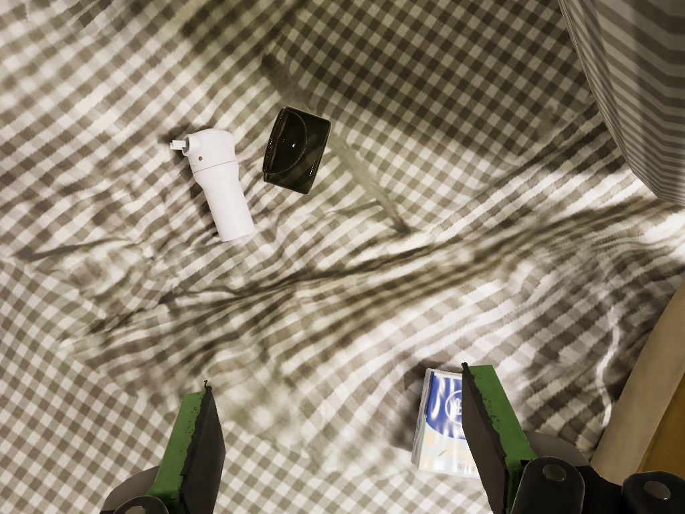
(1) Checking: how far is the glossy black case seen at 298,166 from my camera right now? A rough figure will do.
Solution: 47 cm
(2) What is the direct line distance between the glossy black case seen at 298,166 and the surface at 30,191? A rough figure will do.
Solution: 24 cm
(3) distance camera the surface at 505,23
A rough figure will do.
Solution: 47 cm
